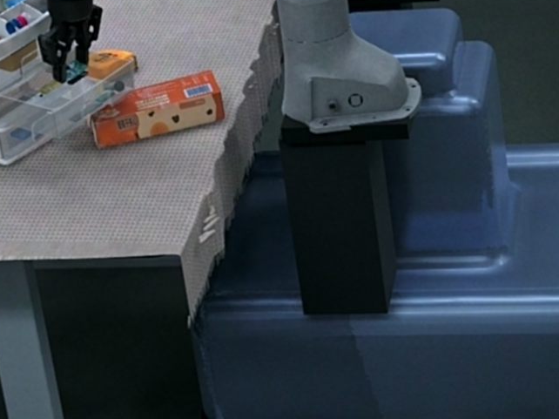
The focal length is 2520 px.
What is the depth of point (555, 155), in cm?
453.8
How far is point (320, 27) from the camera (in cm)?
396.2
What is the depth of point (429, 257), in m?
4.28
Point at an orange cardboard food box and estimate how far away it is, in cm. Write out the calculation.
Position in the image: (177, 108)
Edges: (88, 126), (220, 93)
Size in pixels = √((220 - 88)² + (126 - 93)²) = 136 px
True size ≈ 22.2 cm
Distance = focal length · true size / size in pixels = 2520 · 22.2 / 136 = 411.4 cm
